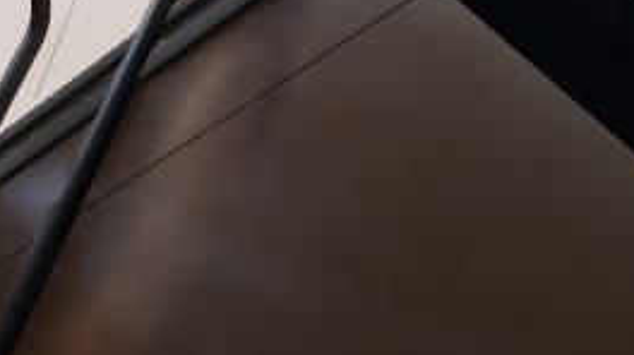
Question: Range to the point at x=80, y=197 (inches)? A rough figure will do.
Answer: 41 in

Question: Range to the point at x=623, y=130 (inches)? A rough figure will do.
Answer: 21 in

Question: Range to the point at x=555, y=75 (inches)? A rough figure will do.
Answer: 20 in

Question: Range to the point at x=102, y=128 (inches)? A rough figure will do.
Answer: 42 in

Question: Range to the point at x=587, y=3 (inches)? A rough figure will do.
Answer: 20 in

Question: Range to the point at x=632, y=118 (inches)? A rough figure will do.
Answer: 21 in

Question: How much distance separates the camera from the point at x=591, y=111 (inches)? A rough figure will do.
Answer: 21 in

